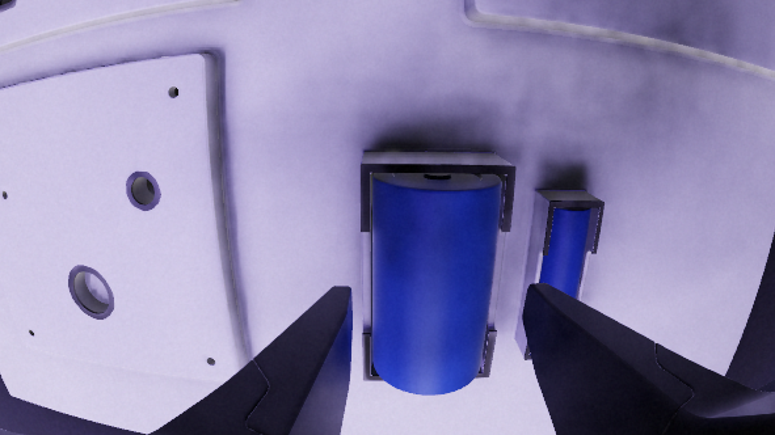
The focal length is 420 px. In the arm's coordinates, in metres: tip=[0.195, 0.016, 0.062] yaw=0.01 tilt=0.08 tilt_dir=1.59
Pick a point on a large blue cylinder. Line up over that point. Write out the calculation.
Large blue cylinder: pixel (409, 239)
Spot straight below the gripper: (438, 296)
Gap right in the image ≈ -0.007 m
Gap up in the image ≈ 0.014 m
Image right, in the arm's axes = (cos(yaw), sin(yaw)) = (cos(0.01), sin(0.01)) = (1.000, 0.010)
Image up, in the arm's axes = (-sin(yaw), cos(yaw)) = (-0.010, 1.000)
Move = gap right * image right + gap up * image up = -0.007 * (1.000, 0.010) + 0.014 * (-0.010, 1.000) = (-0.007, 0.014) m
New position = tip + move = (0.195, 0.016) + (-0.007, 0.014) = (0.188, 0.030) m
Length of the move = sqrt((-0.007)^2 + 0.014^2) = 0.016 m
Lined up to begin with (within 0.02 m)? 0.016 < 0.02, so yes
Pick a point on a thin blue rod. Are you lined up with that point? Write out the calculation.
Thin blue rod: pixel (565, 236)
Spot straight below the gripper: (438, 296)
Gap right in the image ≈ 0.040 m
Gap up in the image ≈ 0.009 m
Image right, in the arm's axes = (cos(yaw), sin(yaw)) = (cos(0.01), sin(0.01)) = (1.000, 0.010)
Image up, in the arm's axes = (-sin(yaw), cos(yaw)) = (-0.010, 1.000)
Move = gap right * image right + gap up * image up = 0.040 * (1.000, 0.010) + 0.009 * (-0.010, 1.000) = (0.040, 0.009) m
New position = tip + move = (0.195, 0.016) + (0.040, 0.009) = (0.235, 0.025) m
Length of the move = sqrt(0.040^2 + 0.009^2) = 0.041 m
Lined up (within 0.02 m)? 0.041 >= 0.02, so no
